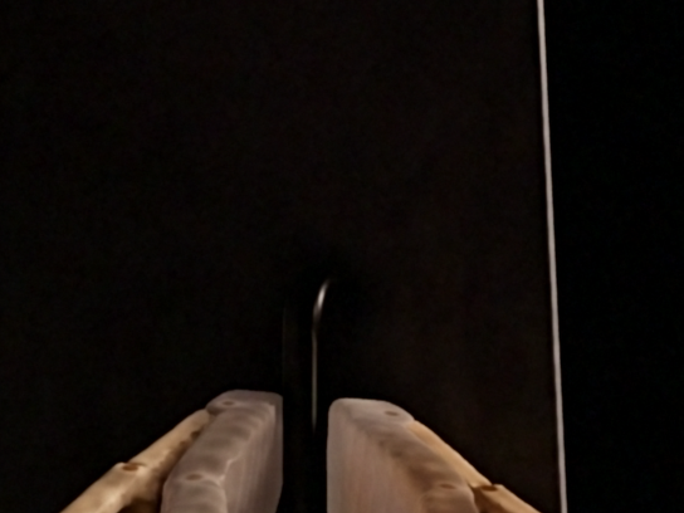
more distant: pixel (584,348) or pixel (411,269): pixel (584,348)
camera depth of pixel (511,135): 204 millimeters
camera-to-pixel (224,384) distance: 213 millimeters
